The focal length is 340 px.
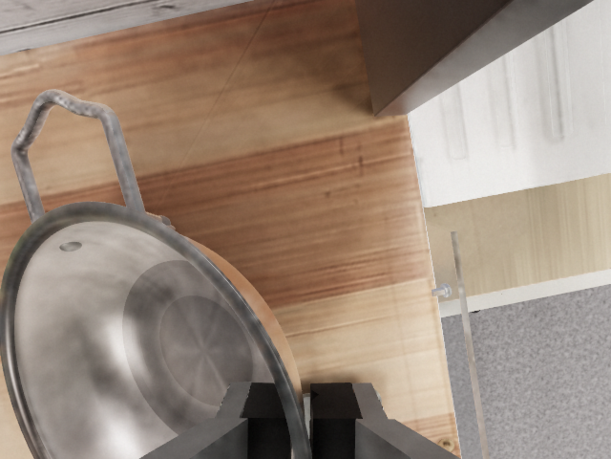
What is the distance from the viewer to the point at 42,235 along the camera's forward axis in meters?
0.08

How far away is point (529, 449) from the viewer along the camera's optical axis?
0.83 meters

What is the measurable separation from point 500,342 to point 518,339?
43 millimetres

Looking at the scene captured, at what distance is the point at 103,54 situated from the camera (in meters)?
0.12

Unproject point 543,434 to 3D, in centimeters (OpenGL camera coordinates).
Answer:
(58.1, -49.9, -82.0)

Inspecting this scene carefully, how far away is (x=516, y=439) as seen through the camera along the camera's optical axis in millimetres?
821

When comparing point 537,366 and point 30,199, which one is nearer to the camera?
point 30,199

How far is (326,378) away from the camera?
139 millimetres

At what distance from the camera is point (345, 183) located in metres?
0.13

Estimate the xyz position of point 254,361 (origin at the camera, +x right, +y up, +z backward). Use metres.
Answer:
(-0.015, -0.038, -0.097)

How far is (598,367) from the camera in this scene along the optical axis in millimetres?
797

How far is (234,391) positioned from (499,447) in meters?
1.02

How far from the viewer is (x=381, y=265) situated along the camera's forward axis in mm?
133

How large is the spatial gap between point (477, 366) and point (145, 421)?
2.818 feet

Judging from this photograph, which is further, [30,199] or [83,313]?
[83,313]

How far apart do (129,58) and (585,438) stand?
1176 millimetres

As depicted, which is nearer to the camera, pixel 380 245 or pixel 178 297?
pixel 178 297
